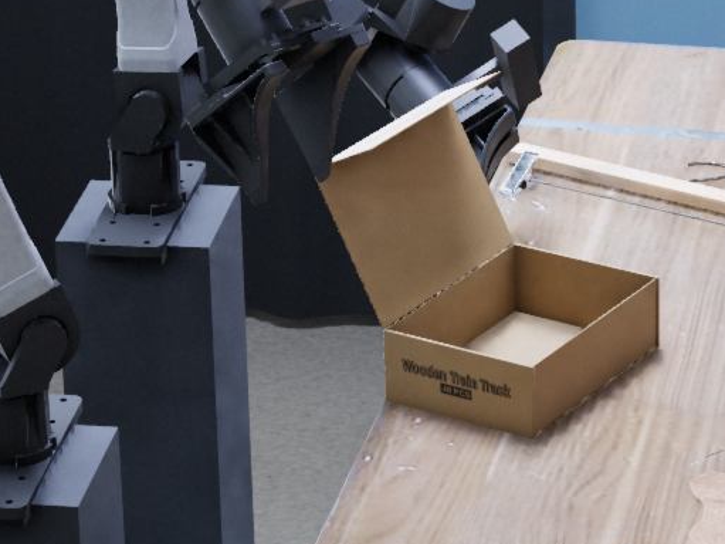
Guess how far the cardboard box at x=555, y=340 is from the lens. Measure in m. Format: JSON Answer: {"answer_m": 3.41}
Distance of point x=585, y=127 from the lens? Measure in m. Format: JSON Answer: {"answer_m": 3.85}
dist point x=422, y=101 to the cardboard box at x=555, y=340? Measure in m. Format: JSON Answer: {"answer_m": 0.25}
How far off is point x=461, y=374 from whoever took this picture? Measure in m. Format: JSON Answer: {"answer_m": 3.26}
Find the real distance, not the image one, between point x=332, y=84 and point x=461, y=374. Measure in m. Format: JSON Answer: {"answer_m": 0.27}
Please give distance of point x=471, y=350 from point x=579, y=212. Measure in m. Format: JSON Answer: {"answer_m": 0.31}
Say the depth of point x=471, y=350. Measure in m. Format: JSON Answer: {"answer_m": 3.40}
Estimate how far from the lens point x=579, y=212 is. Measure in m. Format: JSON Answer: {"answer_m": 3.67}
